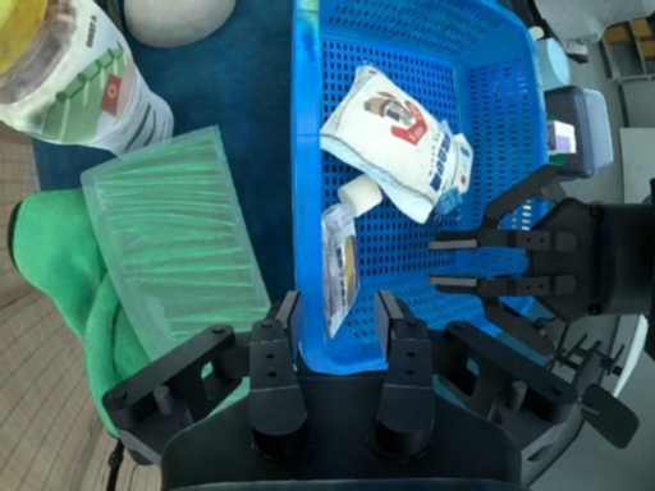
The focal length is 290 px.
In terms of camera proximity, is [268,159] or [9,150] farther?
[9,150]

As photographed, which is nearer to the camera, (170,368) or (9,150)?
(170,368)

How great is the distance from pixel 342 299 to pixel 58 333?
41.18 inches

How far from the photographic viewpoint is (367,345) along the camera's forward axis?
0.227 meters

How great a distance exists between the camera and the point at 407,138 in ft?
0.780

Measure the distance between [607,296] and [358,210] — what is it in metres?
0.208

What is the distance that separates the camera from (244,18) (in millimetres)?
223

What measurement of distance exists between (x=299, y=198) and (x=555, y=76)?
1.137 ft

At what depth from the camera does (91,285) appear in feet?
0.611

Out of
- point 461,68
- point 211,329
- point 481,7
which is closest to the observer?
point 211,329

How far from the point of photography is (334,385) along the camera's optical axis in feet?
0.245

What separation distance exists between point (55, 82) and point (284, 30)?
0.804ft

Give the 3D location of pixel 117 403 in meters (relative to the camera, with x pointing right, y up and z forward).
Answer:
(-0.057, -0.042, 0.057)

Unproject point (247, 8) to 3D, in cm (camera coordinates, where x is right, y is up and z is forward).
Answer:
(-8.0, 23.8, 22.1)

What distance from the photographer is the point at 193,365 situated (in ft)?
0.270

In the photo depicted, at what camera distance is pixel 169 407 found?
6.6cm

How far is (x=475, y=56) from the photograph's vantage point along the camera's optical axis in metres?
0.275

